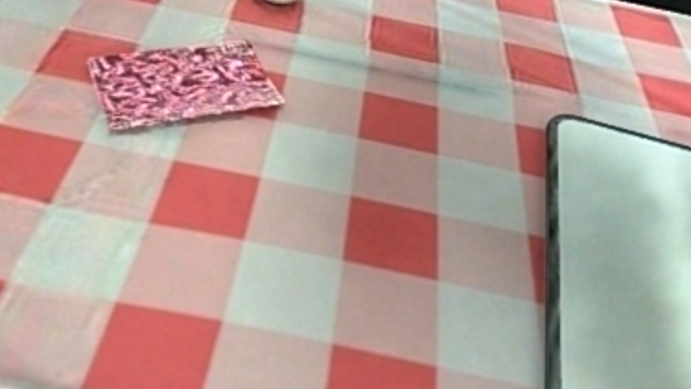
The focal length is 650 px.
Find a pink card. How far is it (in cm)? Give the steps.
Pixel: (238, 70)
Edges: (97, 94), (263, 69)
Apparent size = √((263 − 97)² + (94 − 69)²) = 168 px
True size ≈ 8.7 cm
Depth = focal length × true size / apparent size = 650 × 8.7 / 168 = 33.7 cm
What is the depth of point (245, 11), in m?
0.38
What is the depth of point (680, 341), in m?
0.26
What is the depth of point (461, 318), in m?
0.26
